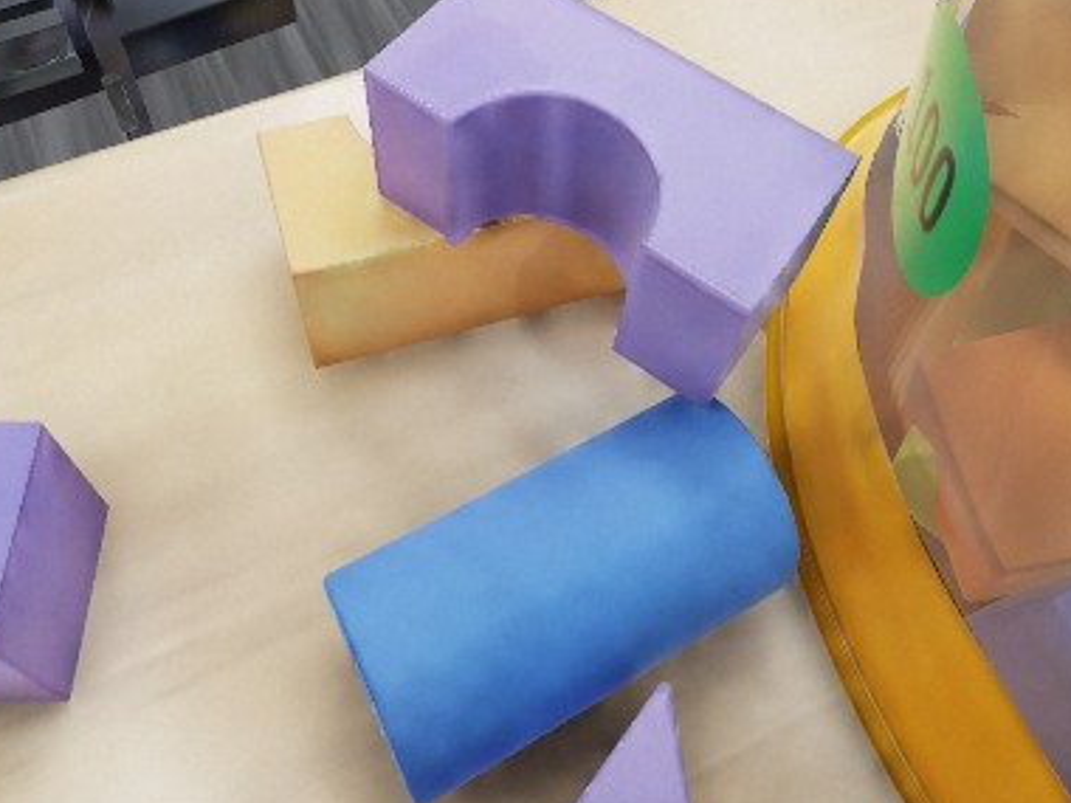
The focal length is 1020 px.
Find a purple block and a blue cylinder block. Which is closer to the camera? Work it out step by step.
Purple block: pixel (522, 139), depth ~ 18.1 cm
Blue cylinder block: pixel (598, 576), depth ~ 16.1 cm
Depths: 16.1 < 18.1
Answer: blue cylinder block
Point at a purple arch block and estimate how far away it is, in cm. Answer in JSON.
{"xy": [4, 576], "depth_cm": 15.9}
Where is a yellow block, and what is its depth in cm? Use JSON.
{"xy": [339, 215], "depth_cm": 19.9}
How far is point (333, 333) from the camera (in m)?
0.213
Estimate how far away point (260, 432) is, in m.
0.214
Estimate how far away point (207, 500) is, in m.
0.205
